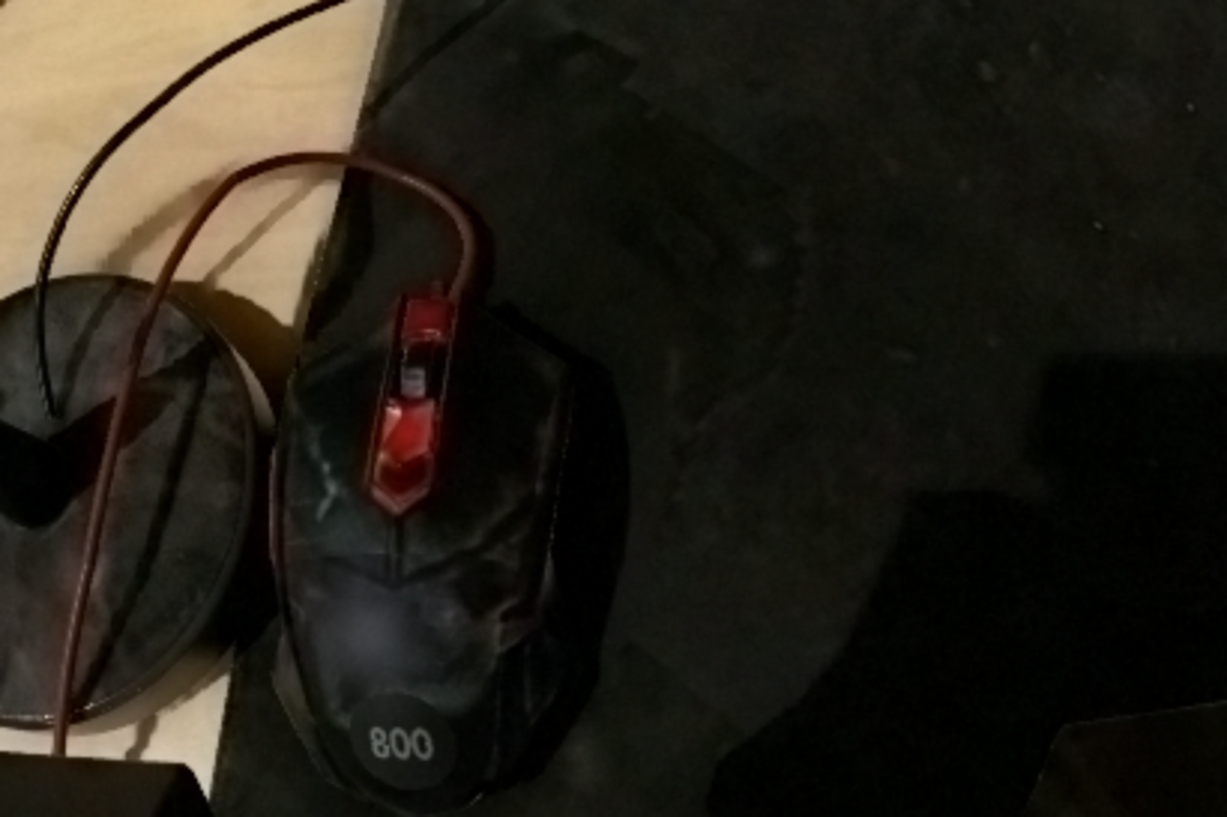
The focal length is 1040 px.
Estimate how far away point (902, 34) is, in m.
0.282
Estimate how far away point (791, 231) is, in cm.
26.7
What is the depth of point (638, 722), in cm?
22.8
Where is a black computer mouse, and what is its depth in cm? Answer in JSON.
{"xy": [426, 426], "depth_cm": 21.7}
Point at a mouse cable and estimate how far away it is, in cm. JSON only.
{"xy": [94, 537], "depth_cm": 21.0}
